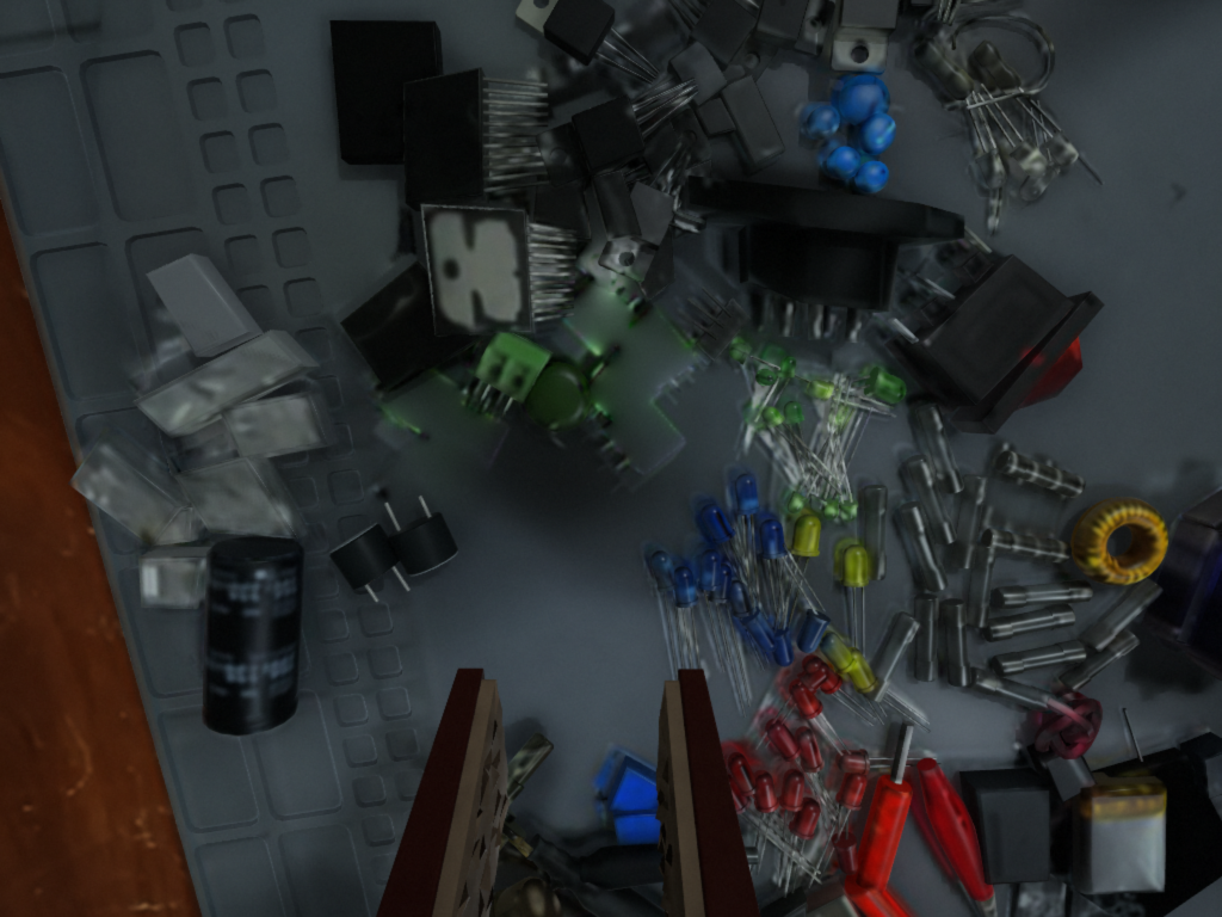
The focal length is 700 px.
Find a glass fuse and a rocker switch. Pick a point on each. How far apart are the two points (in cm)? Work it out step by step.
Glass fuse: at (940, 442), depth ≈ 15.1 cm
Rocker switch: at (1001, 354), depth ≈ 14.1 cm
Offset across the image ≈ 1.9 cm
Depth offset = 15.1 − 14.1 = 1.0 cm
Straight-line distance = √(offset across the image² + depth offset²) = √(1.9² + 1.0²) = 2.1 cm
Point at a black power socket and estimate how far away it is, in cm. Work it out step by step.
Position in the image: (856, 248)
Edges: (809, 340), (826, 191)
Size in the image = √((826 − 809)² + (340 − 191)²) = 150 px
Real size ≈ 2.9 cm
Depth = focal length × real size / size in the image = 700 × 2.9 / 150 = 13.5 cm
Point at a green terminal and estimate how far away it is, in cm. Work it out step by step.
Position in the image: (501, 361)
Edges: (480, 358), (532, 387)
Size in the image = √((532 − 480)² + (387 − 358)²) = 60 px
Real size ≈ 1.2 cm
Depth = focal length × real size / size in the image = 700 × 1.2 / 60 = 14.0 cm
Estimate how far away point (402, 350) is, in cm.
14.5
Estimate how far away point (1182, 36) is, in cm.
14.4
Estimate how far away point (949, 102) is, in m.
0.145
